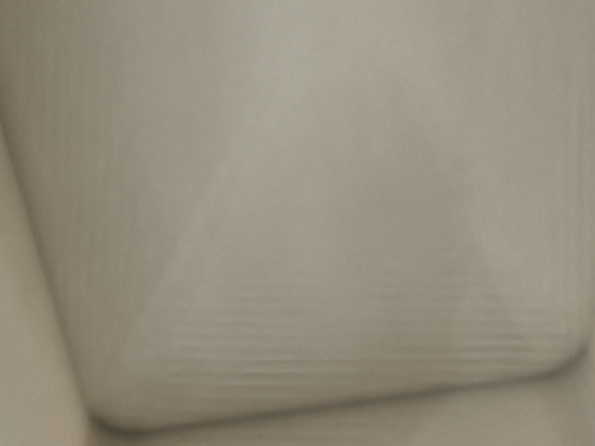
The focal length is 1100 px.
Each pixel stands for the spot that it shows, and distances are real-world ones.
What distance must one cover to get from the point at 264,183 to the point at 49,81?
54 millimetres

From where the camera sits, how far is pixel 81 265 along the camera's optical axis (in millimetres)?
267

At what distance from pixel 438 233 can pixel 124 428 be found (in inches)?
4.19

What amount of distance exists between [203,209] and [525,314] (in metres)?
0.10

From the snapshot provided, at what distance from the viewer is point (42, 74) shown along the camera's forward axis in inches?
9.02

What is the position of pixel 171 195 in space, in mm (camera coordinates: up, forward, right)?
(6, 256, -29)

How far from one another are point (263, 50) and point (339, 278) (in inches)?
2.88

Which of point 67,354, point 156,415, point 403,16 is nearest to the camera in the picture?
point 403,16

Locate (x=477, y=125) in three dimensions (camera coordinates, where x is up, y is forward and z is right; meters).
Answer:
(0.023, 0.252, 0.041)

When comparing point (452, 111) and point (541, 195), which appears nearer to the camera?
point (452, 111)

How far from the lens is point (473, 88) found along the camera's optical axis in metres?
0.24

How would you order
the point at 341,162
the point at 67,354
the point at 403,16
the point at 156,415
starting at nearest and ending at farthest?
the point at 403,16, the point at 341,162, the point at 67,354, the point at 156,415

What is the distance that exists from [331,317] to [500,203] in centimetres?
5.5

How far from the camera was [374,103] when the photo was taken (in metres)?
0.24

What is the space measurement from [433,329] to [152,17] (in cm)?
12.3

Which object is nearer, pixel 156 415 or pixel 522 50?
pixel 522 50

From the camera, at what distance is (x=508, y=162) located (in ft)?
0.86

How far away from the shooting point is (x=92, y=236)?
0.26 meters

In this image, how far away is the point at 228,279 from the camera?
277 mm

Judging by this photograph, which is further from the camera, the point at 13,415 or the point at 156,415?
the point at 156,415

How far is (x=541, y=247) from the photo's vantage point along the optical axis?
0.28 metres

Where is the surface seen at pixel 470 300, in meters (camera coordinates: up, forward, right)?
(-0.021, 0.293, 0.047)

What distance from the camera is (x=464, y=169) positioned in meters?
0.26
